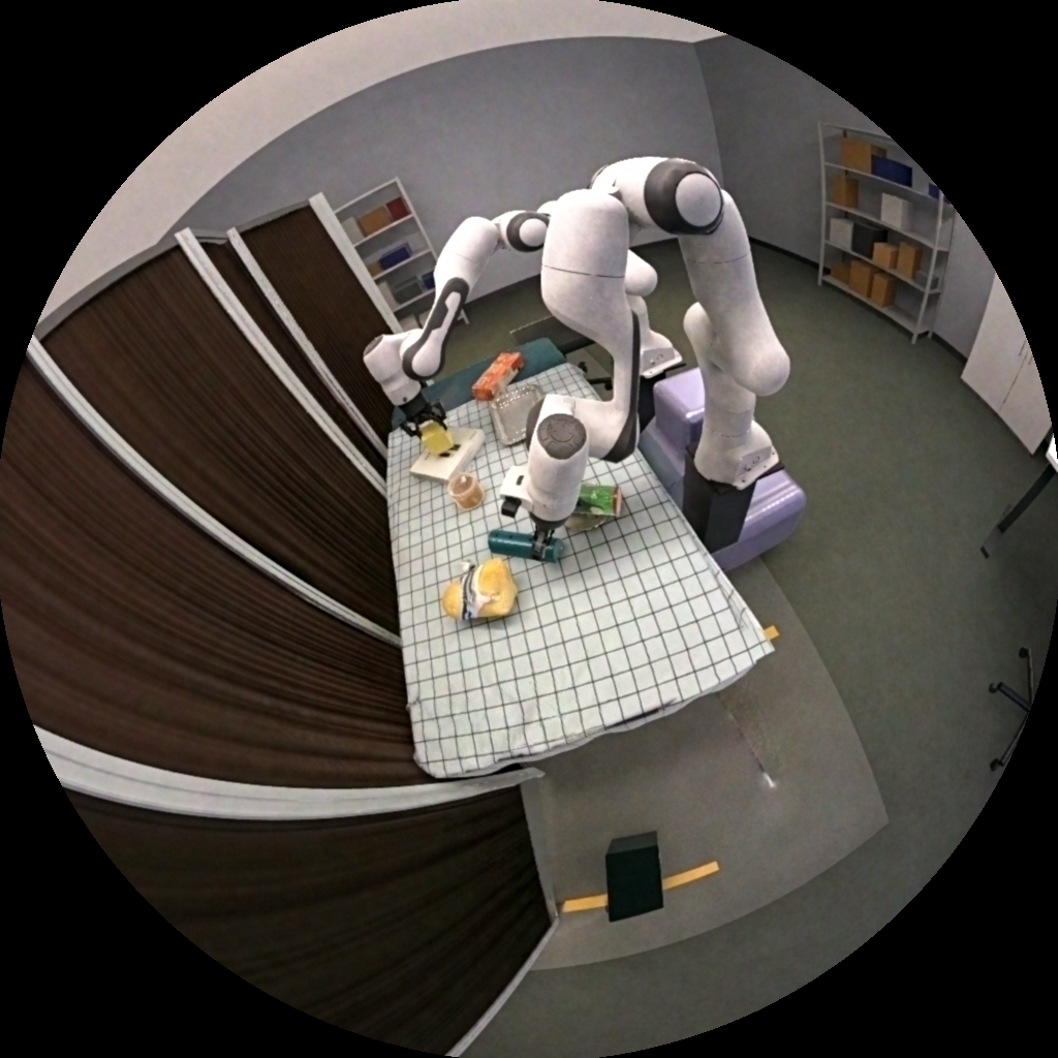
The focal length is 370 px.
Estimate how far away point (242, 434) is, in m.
0.632
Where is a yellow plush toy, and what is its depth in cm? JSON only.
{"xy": [477, 587], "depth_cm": 69.2}
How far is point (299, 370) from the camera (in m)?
0.985
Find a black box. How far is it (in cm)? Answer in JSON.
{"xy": [629, 864], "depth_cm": 76.0}
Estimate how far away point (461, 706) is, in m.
0.687
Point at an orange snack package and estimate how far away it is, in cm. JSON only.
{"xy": [512, 366], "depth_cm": 124.0}
